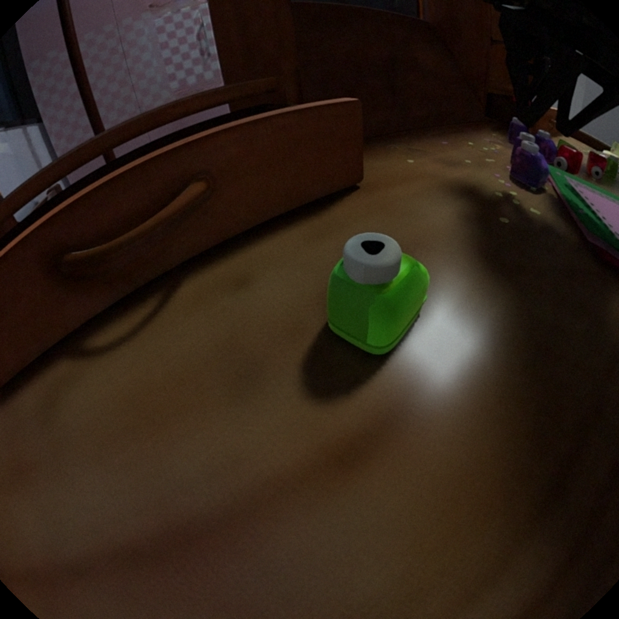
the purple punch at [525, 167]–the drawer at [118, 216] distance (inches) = 10.4
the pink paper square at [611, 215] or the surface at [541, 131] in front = pink paper square at [611, 215]
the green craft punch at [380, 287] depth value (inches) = 2.7
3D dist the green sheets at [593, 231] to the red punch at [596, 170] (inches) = 8.7
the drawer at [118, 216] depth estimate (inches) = 3.7
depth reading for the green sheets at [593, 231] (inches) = 4.1
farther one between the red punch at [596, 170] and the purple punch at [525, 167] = red punch
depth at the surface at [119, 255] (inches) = 4.1
